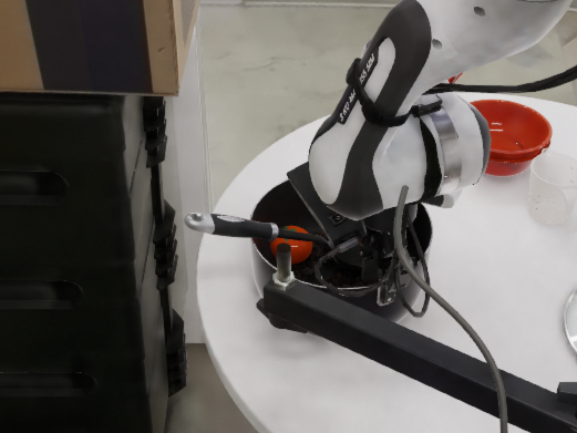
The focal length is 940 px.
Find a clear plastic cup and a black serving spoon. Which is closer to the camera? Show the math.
Clear plastic cup: at (564, 182), depth: about 145.2 cm
Black serving spoon: at (237, 229), depth: about 117.9 cm
Depths: 117.9 < 145.2
Answer: black serving spoon
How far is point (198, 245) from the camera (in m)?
1.990
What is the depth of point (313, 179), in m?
0.907
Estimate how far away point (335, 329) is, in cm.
65.4
